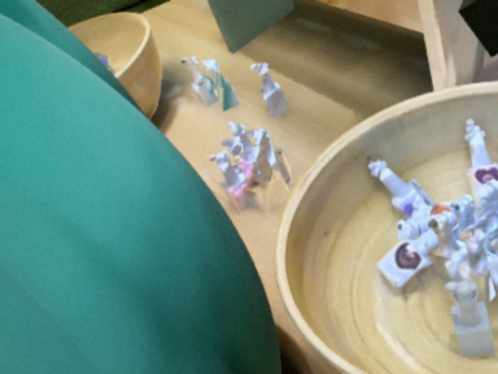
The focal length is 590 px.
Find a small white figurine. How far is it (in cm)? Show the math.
Position in the image: (400, 272)
Endpoints: (399, 242), (423, 270)
Apparent size = sqrt((423 - 399)**2 + (270 - 242)**2) = 37 px
Actual size ~ 3.0 cm
Depth = focal length * actual size / apparent size = 590 * 3.0 / 37 = 47.8 cm
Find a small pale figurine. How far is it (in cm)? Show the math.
Position in the image: (276, 101)
Endpoints: (257, 65), (282, 114)
Apparent size = sqrt((282 - 257)**2 + (114 - 65)**2) = 55 px
Actual size ~ 7.2 cm
Depth = focal length * actual size / apparent size = 590 * 7.2 / 55 = 77.2 cm
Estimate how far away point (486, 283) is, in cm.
44.8
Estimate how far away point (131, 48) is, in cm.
88.0
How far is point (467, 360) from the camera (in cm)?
43.4
